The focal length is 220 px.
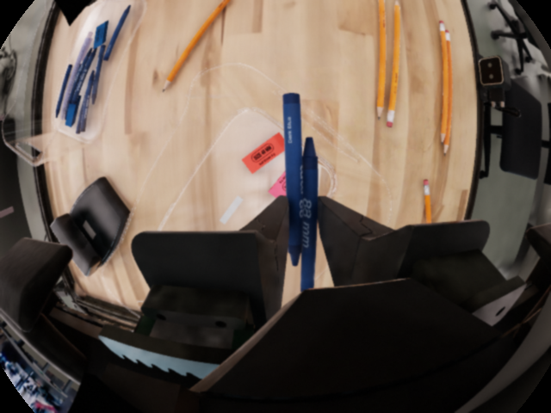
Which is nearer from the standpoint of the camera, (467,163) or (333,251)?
(333,251)

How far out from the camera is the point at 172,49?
19.3cm

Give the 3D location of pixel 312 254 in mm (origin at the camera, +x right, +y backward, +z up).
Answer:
(19, -112, -25)

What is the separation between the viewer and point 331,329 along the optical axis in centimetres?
2.0

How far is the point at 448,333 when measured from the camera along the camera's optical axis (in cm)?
1.6

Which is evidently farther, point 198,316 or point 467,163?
point 467,163

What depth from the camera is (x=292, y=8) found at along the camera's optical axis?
178 millimetres

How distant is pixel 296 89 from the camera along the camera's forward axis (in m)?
0.211

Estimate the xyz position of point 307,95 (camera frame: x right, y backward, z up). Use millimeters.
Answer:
(35, -213, 119)

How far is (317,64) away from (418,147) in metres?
0.157

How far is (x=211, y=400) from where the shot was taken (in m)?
0.013

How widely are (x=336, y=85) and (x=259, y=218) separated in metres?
0.202

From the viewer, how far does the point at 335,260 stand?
82 mm

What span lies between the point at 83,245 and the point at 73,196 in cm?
9.2

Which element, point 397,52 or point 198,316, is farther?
point 397,52

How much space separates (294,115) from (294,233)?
0.185 feet

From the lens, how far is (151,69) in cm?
20.0
